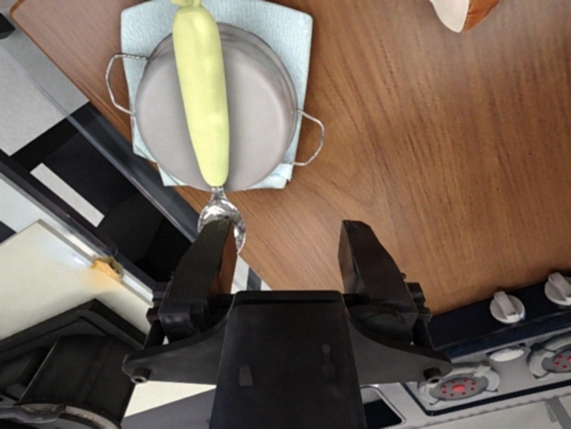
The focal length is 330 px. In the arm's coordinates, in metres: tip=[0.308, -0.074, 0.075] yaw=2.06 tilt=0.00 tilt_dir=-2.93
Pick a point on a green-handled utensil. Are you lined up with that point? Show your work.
Green-handled utensil: pixel (211, 89)
Where the gripper would land: (286, 154)
Gap right in the image: about -0.036 m
Gap up in the image: about 0.056 m
Image right, in the arm's axes = (cos(yaw), sin(yaw)) = (cos(2.06), sin(2.06)) = (-0.470, 0.883)
Image up, in the arm's axes = (-sin(yaw), cos(yaw)) = (-0.883, -0.470)
Move = gap right * image right + gap up * image up = -0.036 * (-0.470, 0.883) + 0.056 * (-0.883, -0.470) = (-0.033, -0.058) m
Goal = tip + move = (0.308, -0.074) + (-0.033, -0.058) = (0.275, -0.132) m
Length of the move = sqrt((-0.033)^2 + (-0.058)^2) = 0.067 m
Lined up (within 0.02 m)? 0.067 >= 0.02, so no
